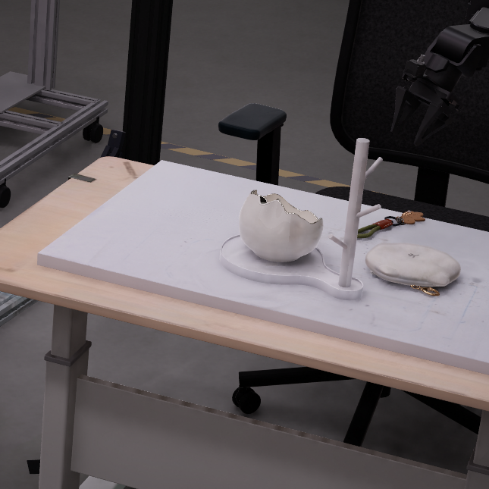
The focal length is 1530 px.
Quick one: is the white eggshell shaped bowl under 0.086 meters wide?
no

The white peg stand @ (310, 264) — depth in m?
Somewhere near 2.45 meters.

